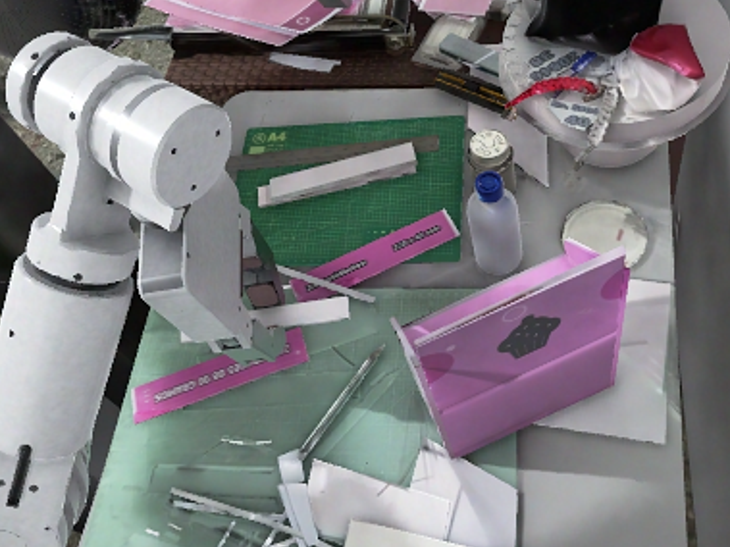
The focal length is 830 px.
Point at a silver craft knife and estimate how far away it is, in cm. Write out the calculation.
Pixel: (338, 403)
Edges: (298, 458), (383, 344)
Size in the image = sqrt((383 - 298)**2 + (458 - 344)**2) = 142 px
Physical size ~ 15.3 cm
Distance from the camera = focal length * physical size / size in the image = 830 * 15.3 / 142 = 89.4 cm
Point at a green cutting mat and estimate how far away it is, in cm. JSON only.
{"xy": [338, 218], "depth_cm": 105.3}
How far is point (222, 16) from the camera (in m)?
1.268
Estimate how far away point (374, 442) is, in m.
0.881
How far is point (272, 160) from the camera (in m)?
1.124
